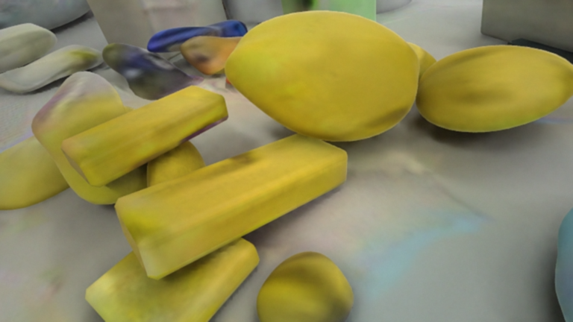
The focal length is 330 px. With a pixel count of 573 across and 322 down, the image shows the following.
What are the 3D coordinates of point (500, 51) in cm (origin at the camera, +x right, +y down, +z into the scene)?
(11.5, -5.9, 17.9)

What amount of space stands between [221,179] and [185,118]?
0.043m

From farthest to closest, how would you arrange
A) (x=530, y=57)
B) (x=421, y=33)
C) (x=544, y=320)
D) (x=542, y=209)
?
1. (x=421, y=33)
2. (x=530, y=57)
3. (x=542, y=209)
4. (x=544, y=320)

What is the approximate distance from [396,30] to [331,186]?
0.254m

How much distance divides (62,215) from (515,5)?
1.172ft

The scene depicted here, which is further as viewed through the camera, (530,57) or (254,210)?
(530,57)

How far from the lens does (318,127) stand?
0.558 feet

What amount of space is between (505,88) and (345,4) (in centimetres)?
21.6

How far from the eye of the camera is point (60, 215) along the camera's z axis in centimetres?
20.1

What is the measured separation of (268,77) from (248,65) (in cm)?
1.2

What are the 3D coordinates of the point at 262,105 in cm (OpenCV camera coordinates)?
(-1.3, -2.9, 17.6)

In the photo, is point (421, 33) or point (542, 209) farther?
point (421, 33)

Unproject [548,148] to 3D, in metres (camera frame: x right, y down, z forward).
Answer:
(0.138, -0.006, 0.175)

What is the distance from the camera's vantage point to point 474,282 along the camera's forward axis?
125 millimetres

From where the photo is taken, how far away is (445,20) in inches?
13.81

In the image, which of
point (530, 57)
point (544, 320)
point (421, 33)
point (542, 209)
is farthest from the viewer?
point (421, 33)

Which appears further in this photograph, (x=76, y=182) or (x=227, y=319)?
(x=76, y=182)

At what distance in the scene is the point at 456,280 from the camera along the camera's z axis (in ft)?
0.417

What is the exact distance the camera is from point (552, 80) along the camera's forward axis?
152mm

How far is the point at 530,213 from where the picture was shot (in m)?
0.145

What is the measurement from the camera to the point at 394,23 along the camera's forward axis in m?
0.371

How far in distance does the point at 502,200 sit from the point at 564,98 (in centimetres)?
5.4

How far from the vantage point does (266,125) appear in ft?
0.797
